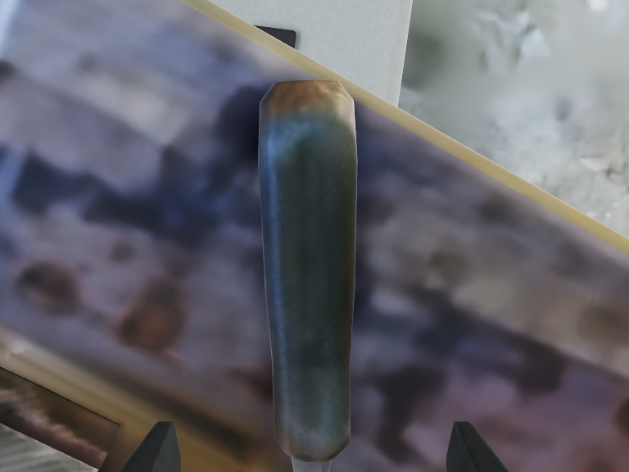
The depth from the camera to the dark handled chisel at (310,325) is 0.165 meters.
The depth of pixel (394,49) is 0.717 meters.
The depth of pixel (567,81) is 0.915 meters.
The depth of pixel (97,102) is 0.178 meters.
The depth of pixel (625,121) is 0.924 meters.
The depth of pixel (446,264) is 0.186 meters.
